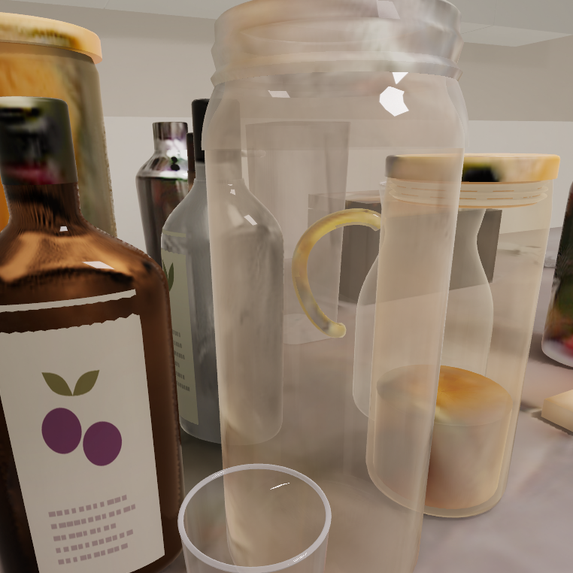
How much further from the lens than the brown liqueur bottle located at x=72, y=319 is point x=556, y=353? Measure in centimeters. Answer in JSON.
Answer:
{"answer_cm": 30.5}
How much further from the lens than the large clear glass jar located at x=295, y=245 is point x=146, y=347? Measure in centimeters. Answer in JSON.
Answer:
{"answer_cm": 3.9}
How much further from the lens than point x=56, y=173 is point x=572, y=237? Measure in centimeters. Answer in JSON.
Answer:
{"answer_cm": 27.8}
